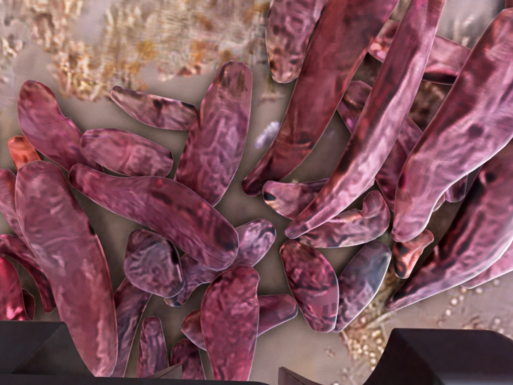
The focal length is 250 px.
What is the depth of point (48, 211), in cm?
14.4
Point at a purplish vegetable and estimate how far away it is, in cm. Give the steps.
Location: (295, 33)
Edges: (266, 25), (308, 43)
Span in the image = √((308 - 266)² + (43 - 25)²) = 46 px
Physical span ≈ 2.8 cm
Distance = focal length × physical span / span in the image = 250 × 2.8 / 46 = 15.2 cm
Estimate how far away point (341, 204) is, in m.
0.14
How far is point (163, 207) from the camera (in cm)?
14.3
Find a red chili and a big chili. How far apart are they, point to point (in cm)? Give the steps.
Red chili: at (226, 309), depth ≈ 14.5 cm
Big chili: at (70, 231), depth ≈ 15.0 cm
Difference in the image plane ≈ 10.5 cm
Depth difference = 15.0 - 14.5 = 0.5 cm
Distance = √(difference in the image plane² + depth difference²) = √(10.5² + 0.5²) = 10.5 cm
